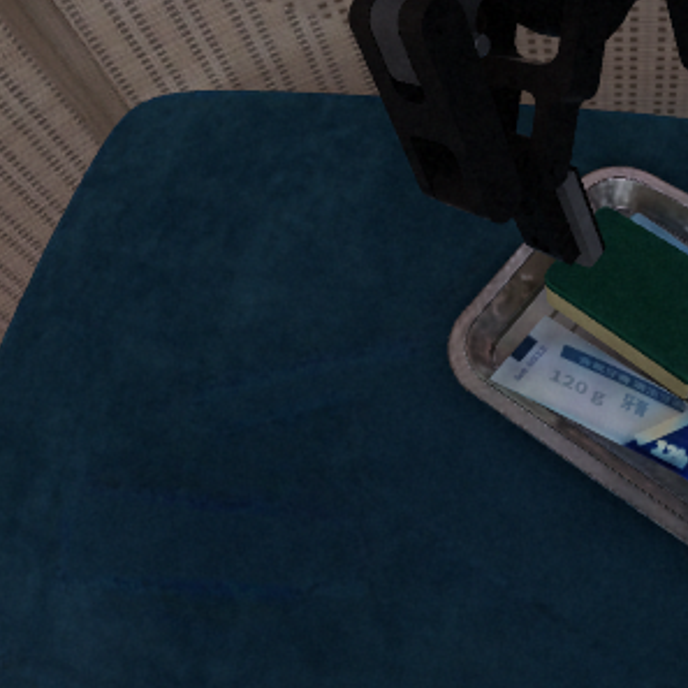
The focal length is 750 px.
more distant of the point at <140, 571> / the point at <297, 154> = The point at <297, 154>
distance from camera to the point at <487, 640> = 0.374 meters
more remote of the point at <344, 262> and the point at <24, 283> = The point at <24, 283>
